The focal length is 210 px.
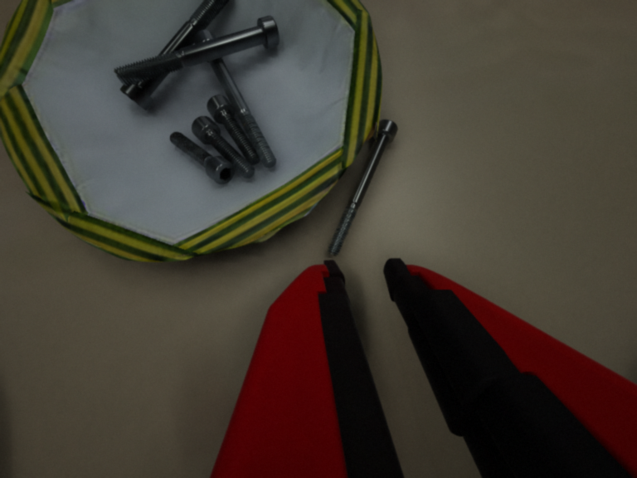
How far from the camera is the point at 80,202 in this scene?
75 millimetres

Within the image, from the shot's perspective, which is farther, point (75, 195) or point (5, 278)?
point (5, 278)

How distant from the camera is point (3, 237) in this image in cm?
10.0

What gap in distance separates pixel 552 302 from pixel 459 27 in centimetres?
14.5

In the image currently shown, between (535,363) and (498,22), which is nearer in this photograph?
(535,363)

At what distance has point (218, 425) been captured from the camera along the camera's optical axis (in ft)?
0.300

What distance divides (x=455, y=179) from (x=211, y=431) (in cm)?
15.9

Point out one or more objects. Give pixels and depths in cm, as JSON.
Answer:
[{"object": "long grey bolt", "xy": [389, 126], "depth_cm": 9.5}, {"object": "short grey bolt", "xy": [212, 165], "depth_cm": 8.2}]

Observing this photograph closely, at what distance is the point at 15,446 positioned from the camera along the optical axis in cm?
9.0

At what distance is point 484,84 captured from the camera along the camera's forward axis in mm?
108

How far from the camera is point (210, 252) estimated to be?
72mm

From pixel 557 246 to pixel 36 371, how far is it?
9.61 inches

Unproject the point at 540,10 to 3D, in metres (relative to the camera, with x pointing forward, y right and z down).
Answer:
(0.113, 0.118, -0.122)

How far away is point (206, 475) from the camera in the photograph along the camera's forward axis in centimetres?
8.9

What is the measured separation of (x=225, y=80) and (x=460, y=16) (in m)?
0.128

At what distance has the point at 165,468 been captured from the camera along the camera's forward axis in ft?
0.294

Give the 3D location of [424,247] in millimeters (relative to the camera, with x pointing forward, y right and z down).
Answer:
(100, 50, 4)
